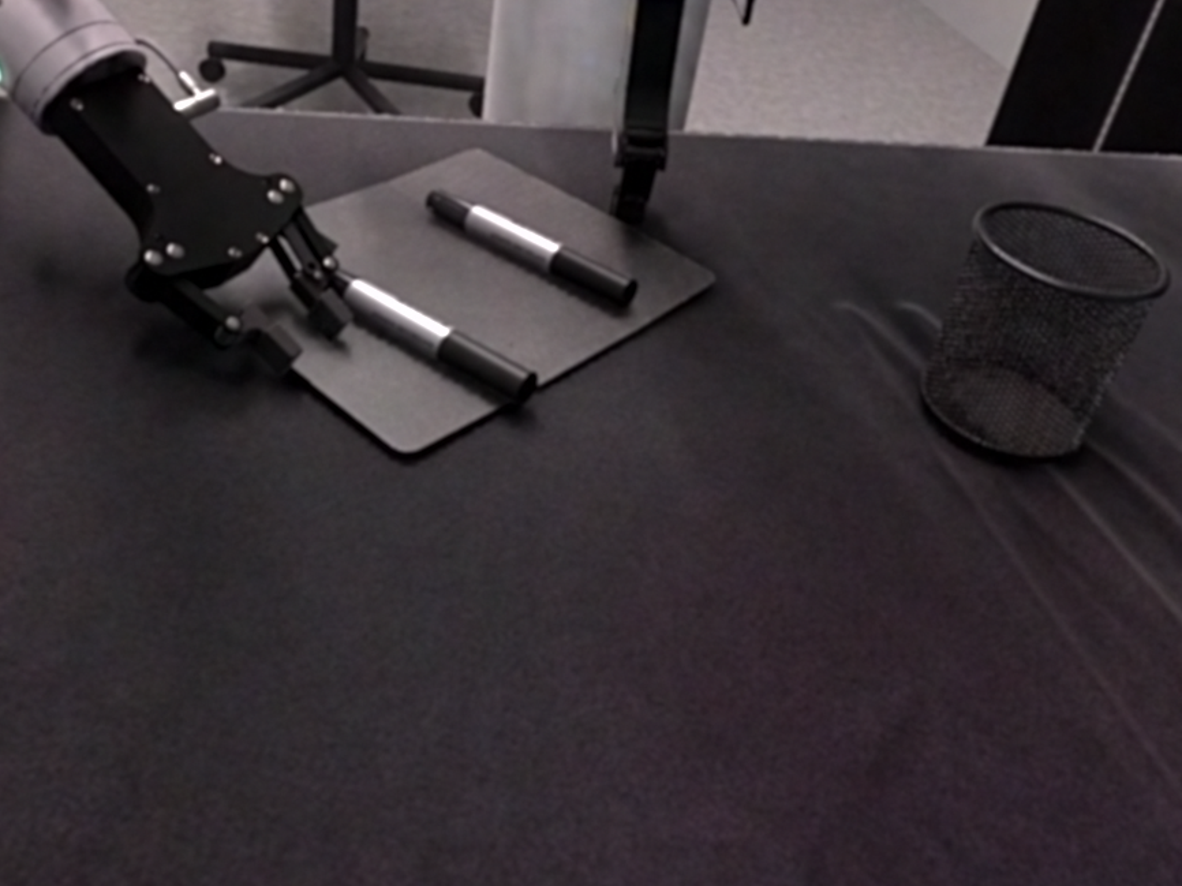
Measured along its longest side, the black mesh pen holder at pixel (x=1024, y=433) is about 5.0 inches.
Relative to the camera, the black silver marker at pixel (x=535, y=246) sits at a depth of 24.1 inches.
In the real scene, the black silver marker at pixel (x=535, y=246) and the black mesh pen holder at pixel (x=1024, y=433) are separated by 10.4 inches, point to point.
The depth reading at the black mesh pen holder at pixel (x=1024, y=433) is 22.2 inches.
